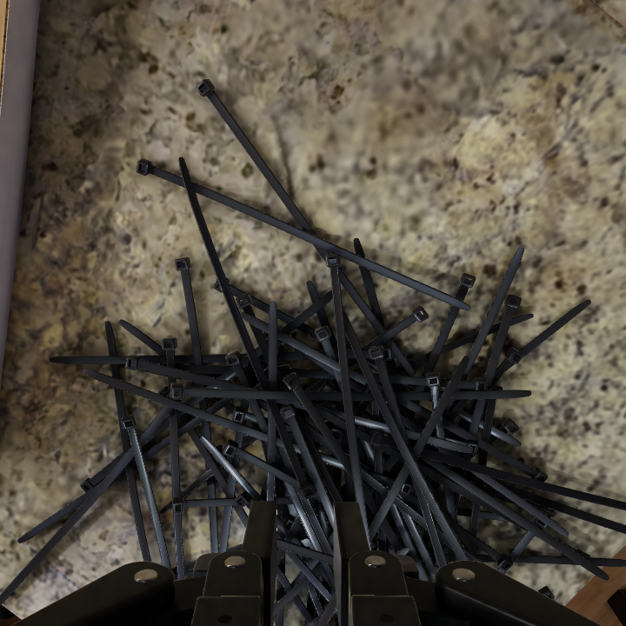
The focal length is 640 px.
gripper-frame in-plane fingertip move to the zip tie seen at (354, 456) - right by 1.0 inches / down by 0.8 inches
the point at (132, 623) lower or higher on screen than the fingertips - lower
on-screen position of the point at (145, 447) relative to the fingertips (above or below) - above
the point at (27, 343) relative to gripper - left by 6.2 inches / up by 1.3 inches / forward by 7.0 inches
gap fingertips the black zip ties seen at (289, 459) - 5.7 inches
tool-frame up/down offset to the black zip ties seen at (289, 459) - down by 0.9 inches
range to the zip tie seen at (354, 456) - 12.9 inches
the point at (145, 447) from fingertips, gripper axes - left by 3.6 inches / down by 1.1 inches / forward by 7.1 inches
